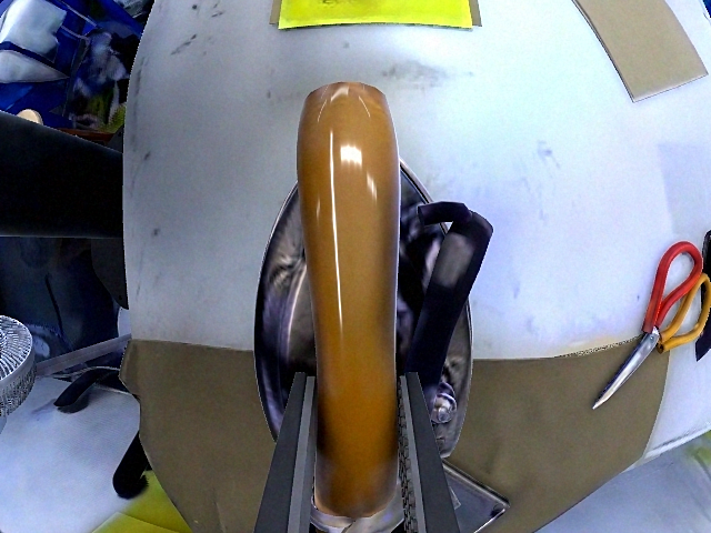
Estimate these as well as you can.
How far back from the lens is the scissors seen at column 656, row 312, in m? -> Roughly 0.228 meters.
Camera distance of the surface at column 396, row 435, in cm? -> That's 10.9 centimeters.
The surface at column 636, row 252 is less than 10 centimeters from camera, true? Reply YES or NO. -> NO
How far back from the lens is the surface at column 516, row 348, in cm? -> Somewhere near 25.2 centimeters.
